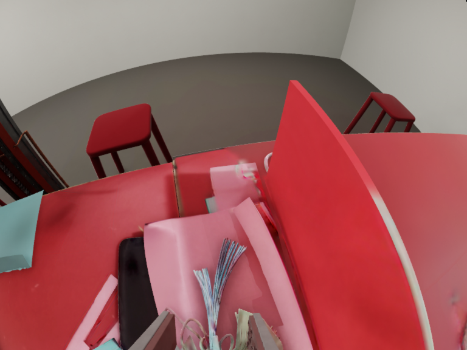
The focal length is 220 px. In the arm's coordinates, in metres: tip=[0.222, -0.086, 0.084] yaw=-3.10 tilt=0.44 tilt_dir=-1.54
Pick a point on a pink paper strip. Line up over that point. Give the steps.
Pink paper strip: at (113, 284)
Where the gripper would land: (216, 328)
Error right in the picture: about -0.115 m
Error up in the picture: about 0.037 m
Picture right, in the arm's axes = (cos(yaw), sin(yaw)) = (cos(-3.10), sin(-3.10)) = (-0.999, -0.042)
Picture up, in the arm's axes = (-sin(yaw), cos(yaw)) = (0.042, -0.999)
Move = error right * picture right + error up * picture up = -0.115 * (-0.999, -0.042) + 0.037 * (0.042, -0.999) = (0.116, -0.032) m
Goal = tip + move = (0.222, -0.086) + (0.116, -0.032) = (0.338, -0.118) m
Length of the move = sqrt(0.116^2 + (-0.032)^2) = 0.120 m
Lined up before the move (within 0.02 m)? 0.120 >= 0.02, so no
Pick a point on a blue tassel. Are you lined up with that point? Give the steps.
Blue tassel: at (208, 296)
Where the gripper would land: (216, 328)
Error right in the picture: about -0.008 m
Error up in the picture: about 0.029 m
Picture right, in the arm's axes = (cos(yaw), sin(yaw)) = (cos(-3.10), sin(-3.10)) = (-0.999, -0.042)
Picture up, in the arm's axes = (-sin(yaw), cos(yaw)) = (0.042, -0.999)
Move = error right * picture right + error up * picture up = -0.008 * (-0.999, -0.042) + 0.029 * (0.042, -0.999) = (0.009, -0.029) m
Goal = tip + move = (0.222, -0.086) + (0.009, -0.029) = (0.231, -0.115) m
Length of the move = sqrt(0.009^2 + (-0.029)^2) = 0.030 m
Lined up (within 0.02 m)? 0.030 >= 0.02, so no
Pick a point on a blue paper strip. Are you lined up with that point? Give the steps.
Blue paper strip: at (105, 348)
Where the gripper would land: (216, 328)
Error right in the picture: about -0.113 m
Error up in the picture: about -0.036 m
Picture right, in the arm's axes = (cos(yaw), sin(yaw)) = (cos(-3.10), sin(-3.10)) = (-0.999, -0.042)
Picture up, in the arm's axes = (-sin(yaw), cos(yaw)) = (0.042, -0.999)
Move = error right * picture right + error up * picture up = -0.113 * (-0.999, -0.042) + (-0.036) * (0.042, -0.999) = (0.111, 0.041) m
Goal = tip + move = (0.222, -0.086) + (0.111, 0.041) = (0.333, -0.045) m
Length of the move = sqrt(0.111^2 + 0.041^2) = 0.118 m
Lined up (within 0.02 m)? 0.118 >= 0.02, so no
